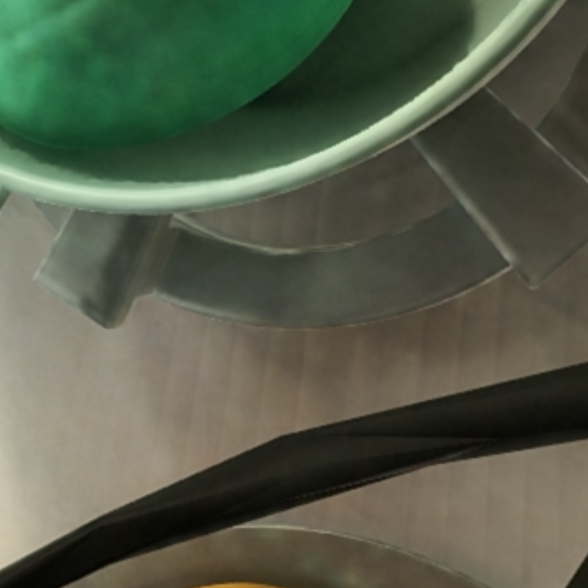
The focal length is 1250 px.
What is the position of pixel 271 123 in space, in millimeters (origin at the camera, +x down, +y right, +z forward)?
(-24, -3, 178)

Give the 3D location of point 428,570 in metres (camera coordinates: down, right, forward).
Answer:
(0.047, 0.023, 0.215)

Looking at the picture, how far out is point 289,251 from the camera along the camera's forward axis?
0.688ft

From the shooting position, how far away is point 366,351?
0.217 metres

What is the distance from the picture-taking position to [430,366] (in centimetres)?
21.4

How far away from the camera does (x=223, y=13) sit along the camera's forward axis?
14.0cm

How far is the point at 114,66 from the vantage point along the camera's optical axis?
0.462ft

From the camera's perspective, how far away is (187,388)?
0.748 ft

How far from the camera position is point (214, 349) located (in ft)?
0.741

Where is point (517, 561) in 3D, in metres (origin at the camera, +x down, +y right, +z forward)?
(0.045, 0.037, 0.212)

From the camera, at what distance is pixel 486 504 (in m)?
0.213

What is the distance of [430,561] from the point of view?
0.215m
